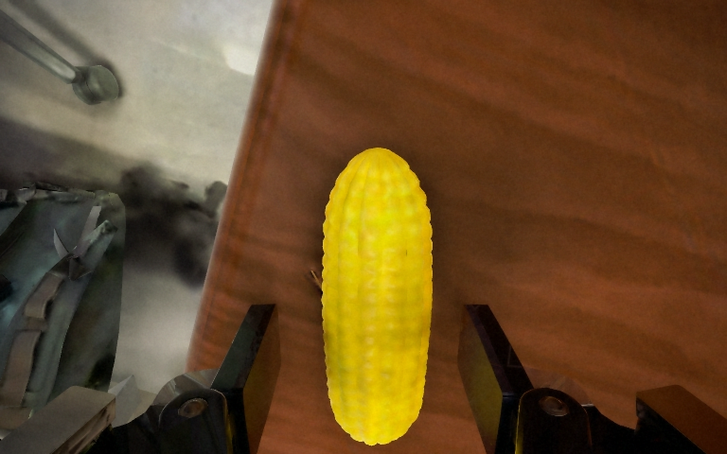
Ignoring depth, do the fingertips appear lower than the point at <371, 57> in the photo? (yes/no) Yes
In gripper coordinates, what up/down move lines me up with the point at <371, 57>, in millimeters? Up 75 millimeters
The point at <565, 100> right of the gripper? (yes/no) Yes
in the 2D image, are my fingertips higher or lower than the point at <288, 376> Higher
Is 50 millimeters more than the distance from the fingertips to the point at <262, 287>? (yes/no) Yes
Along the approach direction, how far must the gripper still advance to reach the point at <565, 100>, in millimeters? 9 millimeters
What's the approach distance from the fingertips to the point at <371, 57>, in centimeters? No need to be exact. 1 centimeter
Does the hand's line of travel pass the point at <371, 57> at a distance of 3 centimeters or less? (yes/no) No
